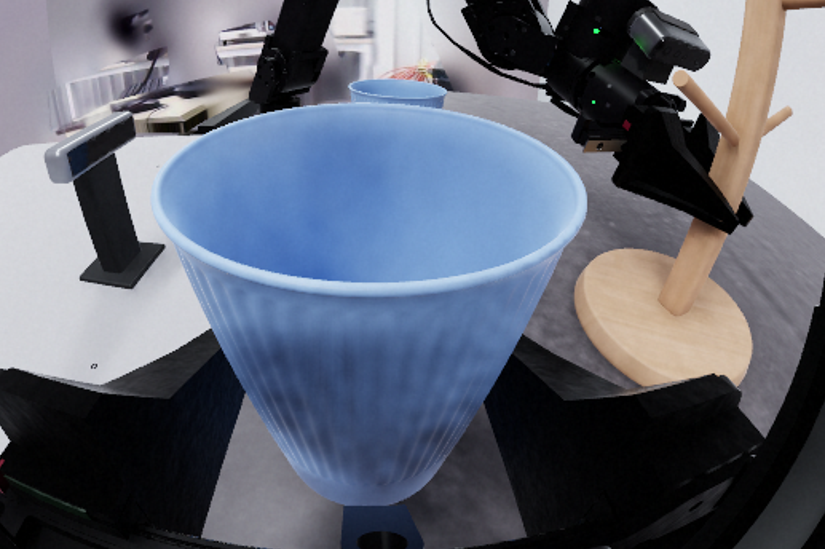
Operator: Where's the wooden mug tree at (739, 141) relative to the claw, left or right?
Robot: right
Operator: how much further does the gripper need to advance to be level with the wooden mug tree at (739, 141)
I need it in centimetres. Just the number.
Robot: 4.9
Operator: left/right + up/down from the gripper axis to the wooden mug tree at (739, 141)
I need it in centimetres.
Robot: right 21.5 / up 6.5
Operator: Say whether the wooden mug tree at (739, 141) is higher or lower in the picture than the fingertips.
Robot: higher
